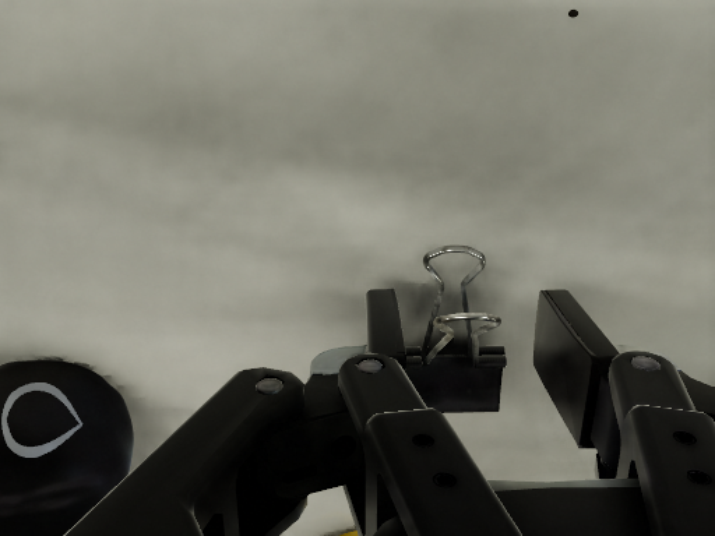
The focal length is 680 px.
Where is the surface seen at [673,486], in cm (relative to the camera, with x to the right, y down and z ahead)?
(4.1, 2.8, 8.8)

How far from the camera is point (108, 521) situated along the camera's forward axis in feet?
0.289

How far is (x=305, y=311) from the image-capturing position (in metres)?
0.189

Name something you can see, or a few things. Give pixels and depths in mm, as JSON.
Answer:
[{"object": "black binder clip", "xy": [464, 385], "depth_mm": 196}]

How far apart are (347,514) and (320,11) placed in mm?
219

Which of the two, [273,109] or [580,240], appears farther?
[580,240]

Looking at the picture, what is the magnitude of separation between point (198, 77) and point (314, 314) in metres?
0.077

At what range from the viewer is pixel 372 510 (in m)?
0.107

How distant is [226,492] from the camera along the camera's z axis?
4.02 inches

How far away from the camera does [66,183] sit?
15.5cm

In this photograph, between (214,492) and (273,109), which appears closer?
(214,492)

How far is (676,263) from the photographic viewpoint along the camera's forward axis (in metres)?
0.178

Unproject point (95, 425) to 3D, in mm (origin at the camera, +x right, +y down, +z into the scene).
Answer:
(-75, 45, 196)

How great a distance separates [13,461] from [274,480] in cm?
9.5

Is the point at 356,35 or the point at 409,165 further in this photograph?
the point at 409,165

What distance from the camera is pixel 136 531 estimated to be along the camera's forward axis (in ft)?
0.282

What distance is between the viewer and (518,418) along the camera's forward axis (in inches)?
9.13

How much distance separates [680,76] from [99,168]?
4.92 inches
